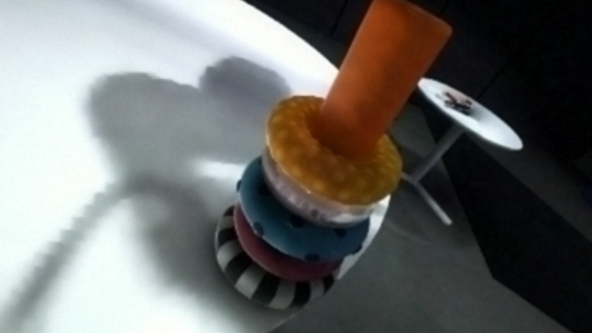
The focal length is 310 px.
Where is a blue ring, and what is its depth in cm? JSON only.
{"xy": [308, 237], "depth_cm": 17.9}
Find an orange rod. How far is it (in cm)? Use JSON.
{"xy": [383, 72], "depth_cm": 14.2}
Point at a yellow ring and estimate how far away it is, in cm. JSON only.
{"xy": [310, 175], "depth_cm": 15.5}
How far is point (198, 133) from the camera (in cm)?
32.9
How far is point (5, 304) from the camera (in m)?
0.164
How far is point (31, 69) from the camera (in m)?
0.297
